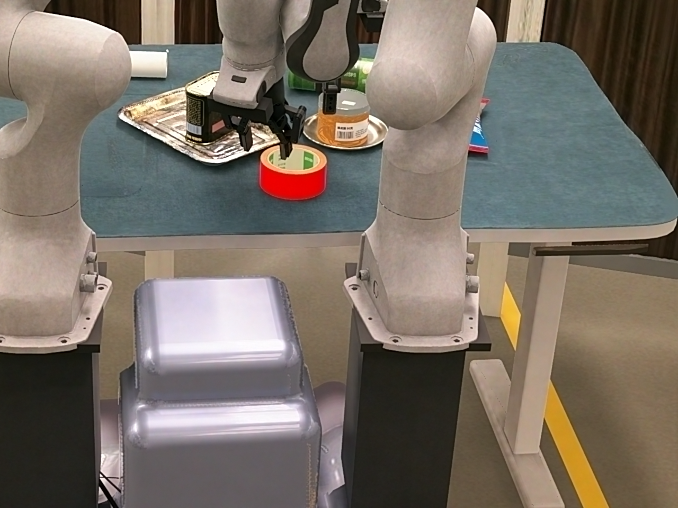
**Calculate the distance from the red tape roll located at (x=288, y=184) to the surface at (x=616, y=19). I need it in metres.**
Approximately 1.04 metres.

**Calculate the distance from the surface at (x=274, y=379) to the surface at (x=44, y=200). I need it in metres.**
Approximately 0.36 metres.

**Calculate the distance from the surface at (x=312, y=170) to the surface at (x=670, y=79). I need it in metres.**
Approximately 1.07 metres.

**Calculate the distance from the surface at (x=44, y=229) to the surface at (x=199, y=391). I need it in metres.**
Approximately 0.28 metres.

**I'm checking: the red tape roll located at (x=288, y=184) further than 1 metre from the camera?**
Yes

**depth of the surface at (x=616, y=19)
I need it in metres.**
The camera is 2.96 metres from the surface at (x=616, y=19).

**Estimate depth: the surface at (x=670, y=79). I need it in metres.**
3.00 metres from the camera.

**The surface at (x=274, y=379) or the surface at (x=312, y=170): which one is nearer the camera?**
The nearer one is the surface at (x=274, y=379).

